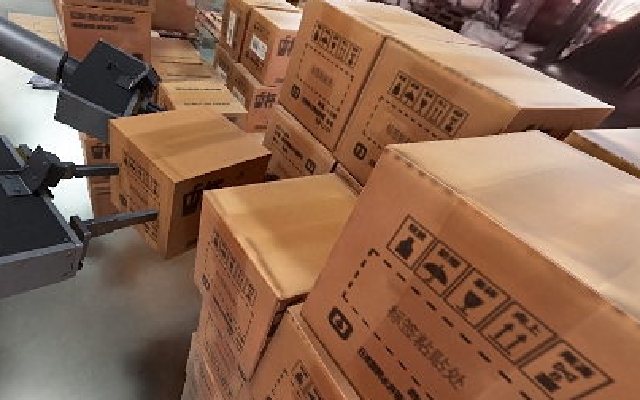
- What depth would a depth sensor at the camera report for pixel <102, 342>?
[a] 264 mm
[b] 387 mm
[c] 181 mm
[d] 567 mm
- [d]
- How far is pixel <421, 135> from pixel <424, 253>?
[a] 802 mm
[b] 188 mm
[c] 388 mm
- [b]
- How far off is pixel <102, 342> from pixel <567, 391>?
[a] 2881 mm
[b] 1123 mm
[c] 701 mm
[d] 1799 mm
- [c]
- What's the z-distance of pixel <115, 123> from the camera?
[a] 233 mm
[b] 362 mm
- [b]
- Depth to pixel <342, 329>, please.
[a] 124 mm
[b] 191 mm
[c] 80 mm
- [b]
- From where the camera stands, is pixel <421, 135> or pixel <143, 5> closer?
[a] pixel <421, 135>
[b] pixel <143, 5>
- [a]
